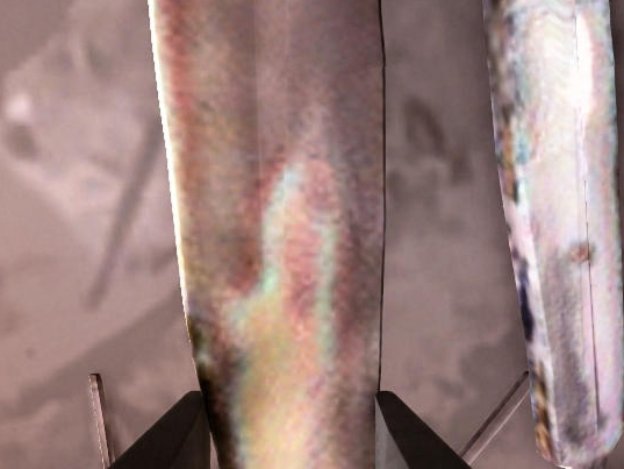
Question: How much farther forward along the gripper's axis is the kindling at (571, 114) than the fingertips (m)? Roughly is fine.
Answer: 0.05 meters

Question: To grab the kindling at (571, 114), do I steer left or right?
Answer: Right

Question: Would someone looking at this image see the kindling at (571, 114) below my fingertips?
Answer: No

